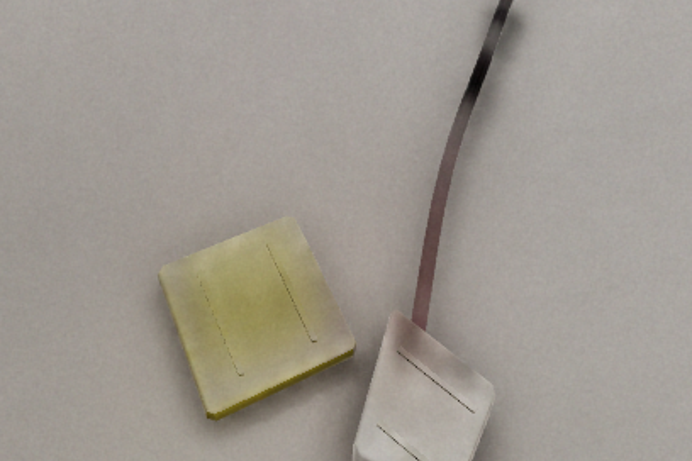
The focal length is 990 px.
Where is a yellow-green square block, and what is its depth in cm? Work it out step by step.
Position in the image: (248, 321)
Opposite edges: (181, 347), (325, 279)
Span in the image = √((325 - 181)² + (347 - 279)²) = 159 px
Actual span ≈ 2.2 cm
Depth = focal length · actual span / span in the image = 990 · 2.2 / 159 = 13.7 cm
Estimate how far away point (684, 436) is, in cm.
13.5
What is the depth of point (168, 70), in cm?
16.7
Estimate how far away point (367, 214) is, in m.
0.153
